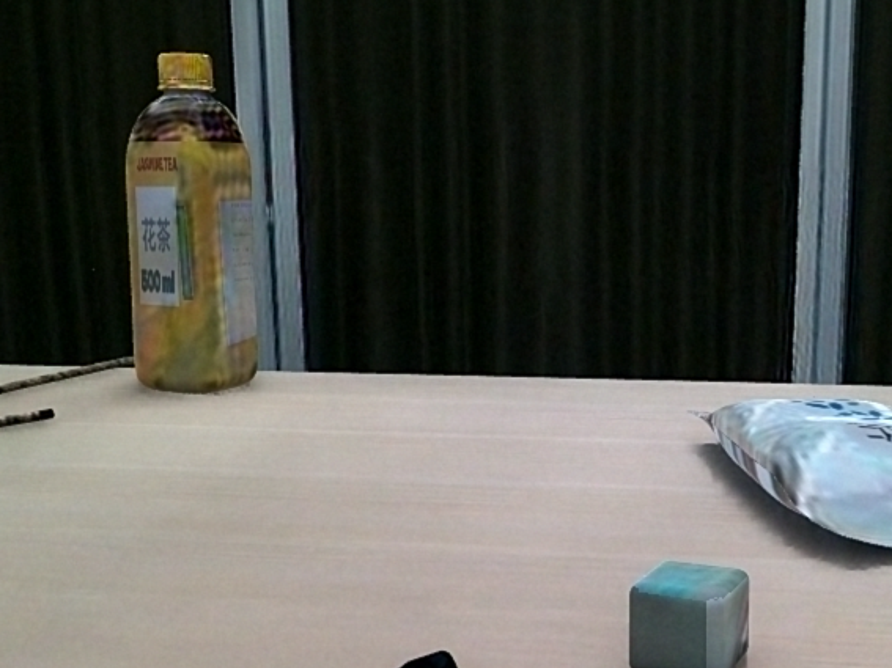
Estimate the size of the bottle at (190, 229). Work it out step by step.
True size ≈ 18.1 cm
Edges: (185, 88), (196, 394)
Apparent size = √((196 − 185)² + (394 − 88)²) = 306 px
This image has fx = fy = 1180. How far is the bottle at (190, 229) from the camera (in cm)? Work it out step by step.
Depth = focal length × true size ÷ apparent size = 1180 × 18.1 ÷ 306 = 69.8 cm
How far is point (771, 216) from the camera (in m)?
1.147
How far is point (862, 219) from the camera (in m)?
1.123
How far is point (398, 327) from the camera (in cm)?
117.0
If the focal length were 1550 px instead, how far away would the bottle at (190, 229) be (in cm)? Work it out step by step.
Depth = focal length × true size ÷ apparent size = 1550 × 18.1 ÷ 306 = 91.7 cm
